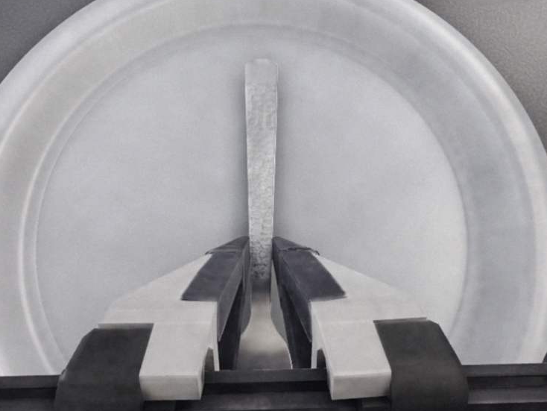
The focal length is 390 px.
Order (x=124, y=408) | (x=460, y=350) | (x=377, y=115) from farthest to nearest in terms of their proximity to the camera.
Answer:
(x=377, y=115) > (x=460, y=350) > (x=124, y=408)

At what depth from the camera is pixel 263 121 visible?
7.05 inches

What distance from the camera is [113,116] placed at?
191mm

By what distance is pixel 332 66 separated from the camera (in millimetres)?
198

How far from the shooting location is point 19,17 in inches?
8.05

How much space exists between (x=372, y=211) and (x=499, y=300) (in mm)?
63

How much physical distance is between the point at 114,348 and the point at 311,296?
0.146ft

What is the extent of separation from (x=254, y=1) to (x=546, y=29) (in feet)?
0.501

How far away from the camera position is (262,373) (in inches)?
3.31

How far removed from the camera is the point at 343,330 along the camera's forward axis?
8.2cm

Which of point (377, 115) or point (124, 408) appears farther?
point (377, 115)

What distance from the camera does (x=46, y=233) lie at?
178 mm

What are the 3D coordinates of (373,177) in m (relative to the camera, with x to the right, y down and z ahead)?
(0.047, -0.013, 0.184)

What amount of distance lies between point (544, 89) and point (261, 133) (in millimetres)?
145

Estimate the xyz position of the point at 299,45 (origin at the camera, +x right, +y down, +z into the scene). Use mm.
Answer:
(14, -82, 200)

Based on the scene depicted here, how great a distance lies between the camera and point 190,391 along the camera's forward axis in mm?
73

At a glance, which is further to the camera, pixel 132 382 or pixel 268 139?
pixel 268 139

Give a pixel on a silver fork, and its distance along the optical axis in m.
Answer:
(271, 346), 0.156 m
